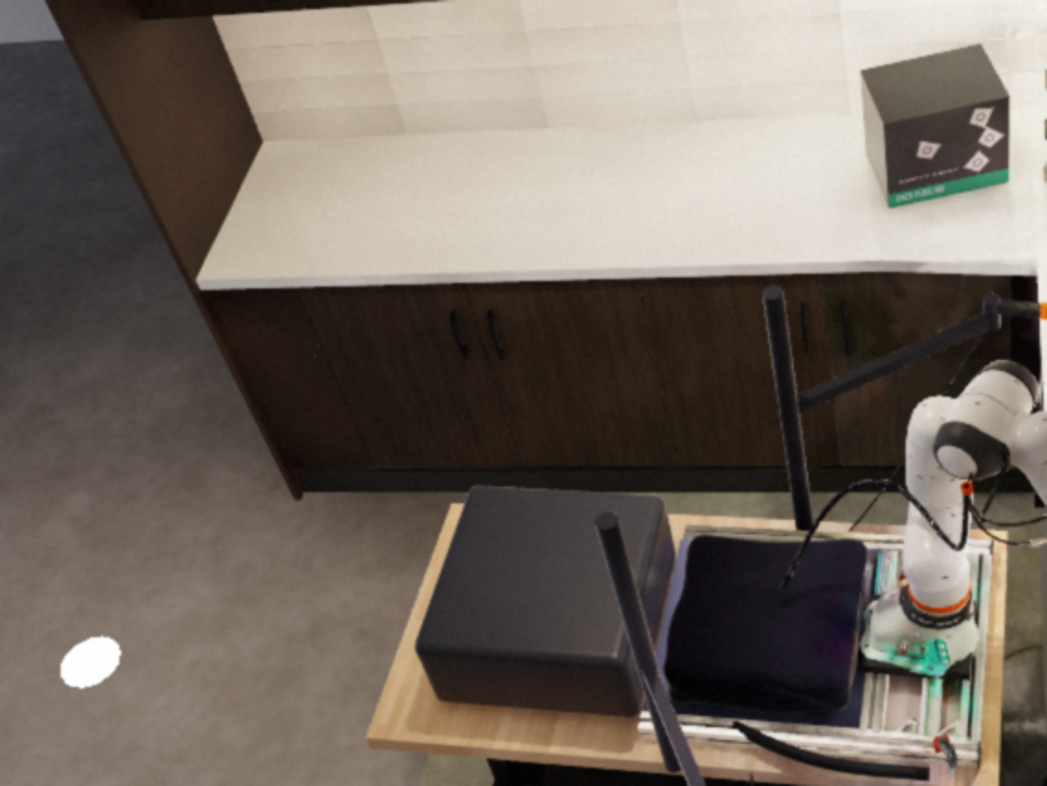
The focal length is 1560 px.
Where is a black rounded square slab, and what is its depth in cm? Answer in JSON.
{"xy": [754, 625], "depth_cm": 294.5}
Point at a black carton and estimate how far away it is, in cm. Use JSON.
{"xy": [919, 105], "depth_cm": 364.1}
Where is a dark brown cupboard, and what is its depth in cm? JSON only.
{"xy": [568, 403], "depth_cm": 421.6}
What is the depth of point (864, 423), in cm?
412.7
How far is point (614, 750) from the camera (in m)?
2.985
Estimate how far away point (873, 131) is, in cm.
377.0
